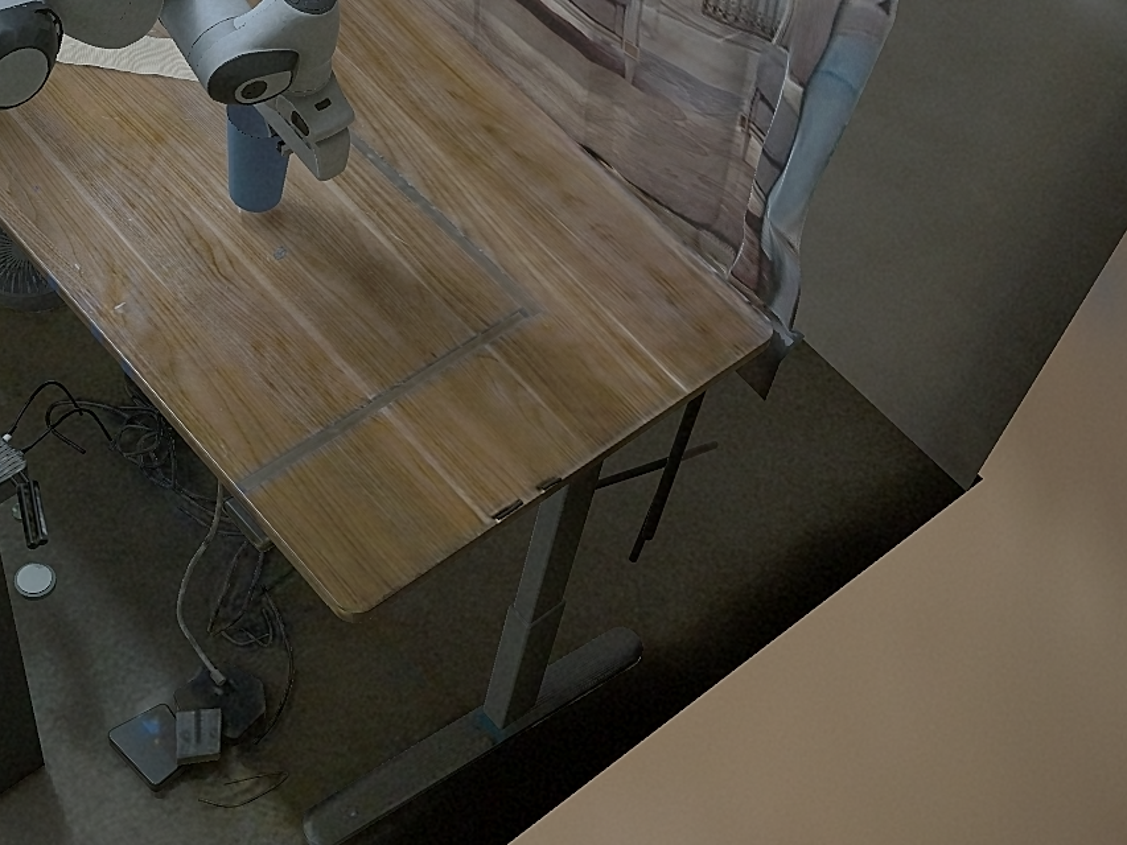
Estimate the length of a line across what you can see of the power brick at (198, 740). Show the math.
Actual size ≈ 8.6 cm
Opposite edges: (198, 709), (198, 761)
Size in the image = 761 - 709 = 52 px
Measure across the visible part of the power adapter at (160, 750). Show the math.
Actual size ≈ 12.1 cm
Opposite edges: (133, 718), (180, 774)
Size in the image = √((180 - 133)² + (774 - 718)²) = 73 px
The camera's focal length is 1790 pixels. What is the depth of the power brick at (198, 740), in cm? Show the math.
Distance = focal length · actual size / size in the image = 1790 · 8.6 / 52 = 296.0 cm
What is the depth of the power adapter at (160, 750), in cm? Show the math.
Distance = focal length · actual size / size in the image = 1790 · 12.1 / 73 = 296.7 cm
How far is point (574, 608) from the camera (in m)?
3.154
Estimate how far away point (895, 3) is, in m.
1.983
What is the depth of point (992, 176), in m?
2.967
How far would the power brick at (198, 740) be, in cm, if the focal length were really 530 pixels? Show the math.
Distance = focal length · actual size / size in the image = 530 · 8.6 / 52 = 87.7 cm
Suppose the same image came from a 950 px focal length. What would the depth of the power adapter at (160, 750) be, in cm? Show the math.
Distance = focal length · actual size / size in the image = 950 · 12.1 / 73 = 157.5 cm
